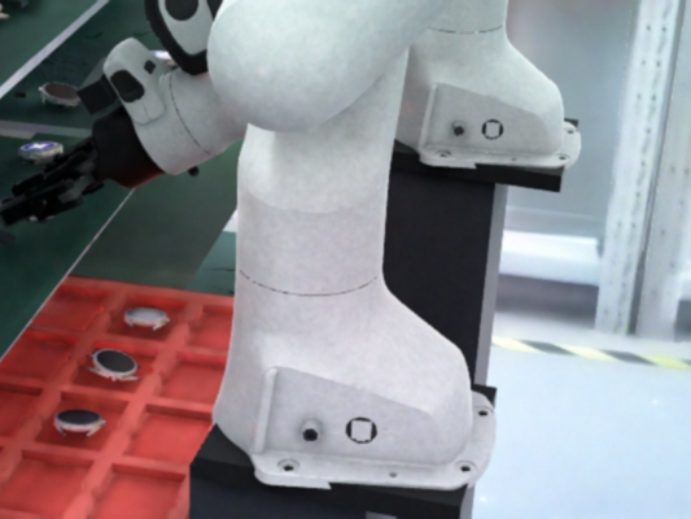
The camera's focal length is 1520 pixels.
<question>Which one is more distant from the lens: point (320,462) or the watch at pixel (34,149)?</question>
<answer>watch at pixel (34,149)</answer>
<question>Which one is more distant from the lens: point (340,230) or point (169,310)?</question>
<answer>point (169,310)</answer>
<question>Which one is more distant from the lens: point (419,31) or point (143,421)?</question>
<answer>point (143,421)</answer>
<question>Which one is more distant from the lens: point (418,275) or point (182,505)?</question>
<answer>point (418,275)</answer>
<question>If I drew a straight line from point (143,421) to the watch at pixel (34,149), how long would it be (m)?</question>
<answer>0.33</answer>
